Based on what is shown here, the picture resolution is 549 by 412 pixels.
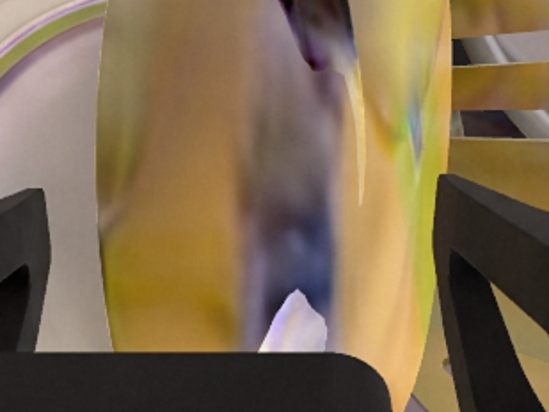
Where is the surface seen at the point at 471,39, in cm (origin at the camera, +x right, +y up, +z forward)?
(7.7, 6.5, 37.9)

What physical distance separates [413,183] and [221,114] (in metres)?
0.062

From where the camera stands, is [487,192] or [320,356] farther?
[487,192]

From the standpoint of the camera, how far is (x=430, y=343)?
0.273m

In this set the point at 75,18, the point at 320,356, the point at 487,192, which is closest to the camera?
the point at 320,356

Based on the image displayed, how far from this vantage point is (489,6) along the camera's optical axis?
0.255 meters

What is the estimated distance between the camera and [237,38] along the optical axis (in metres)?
0.158

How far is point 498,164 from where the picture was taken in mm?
274

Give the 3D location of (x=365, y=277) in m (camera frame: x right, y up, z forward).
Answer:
(0.016, -0.012, 0.170)

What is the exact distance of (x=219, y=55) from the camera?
6.20 inches

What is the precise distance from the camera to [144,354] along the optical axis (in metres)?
0.086

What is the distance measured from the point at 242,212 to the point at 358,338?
0.033 metres

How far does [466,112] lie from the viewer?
56.3 cm

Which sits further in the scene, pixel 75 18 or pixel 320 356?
pixel 75 18

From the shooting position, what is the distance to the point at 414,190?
208mm

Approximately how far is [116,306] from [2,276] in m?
0.027

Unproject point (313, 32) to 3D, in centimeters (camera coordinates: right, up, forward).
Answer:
(0.6, 2.8, 15.8)

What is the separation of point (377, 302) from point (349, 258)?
0.052 ft

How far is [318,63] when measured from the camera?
15.9cm

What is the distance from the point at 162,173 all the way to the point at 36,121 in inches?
1.47

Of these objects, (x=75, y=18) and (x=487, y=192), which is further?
(x=75, y=18)

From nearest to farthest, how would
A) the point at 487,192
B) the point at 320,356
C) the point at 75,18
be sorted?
the point at 320,356, the point at 487,192, the point at 75,18
